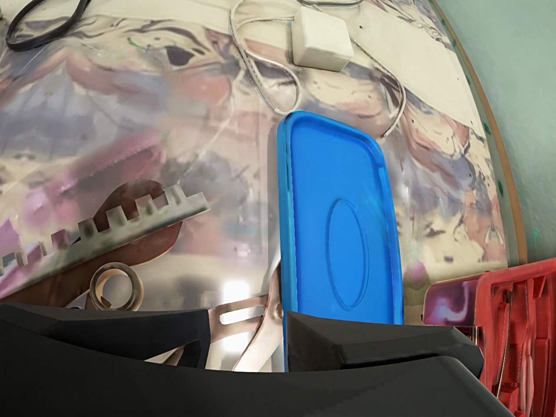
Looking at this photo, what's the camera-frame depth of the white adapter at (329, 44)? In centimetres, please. 22 cm
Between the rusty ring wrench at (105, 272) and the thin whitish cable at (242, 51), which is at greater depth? the thin whitish cable
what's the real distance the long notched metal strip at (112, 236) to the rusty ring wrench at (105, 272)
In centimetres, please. 2 cm
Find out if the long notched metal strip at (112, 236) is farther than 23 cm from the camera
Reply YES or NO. NO
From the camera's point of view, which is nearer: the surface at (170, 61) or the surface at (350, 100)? the surface at (170, 61)
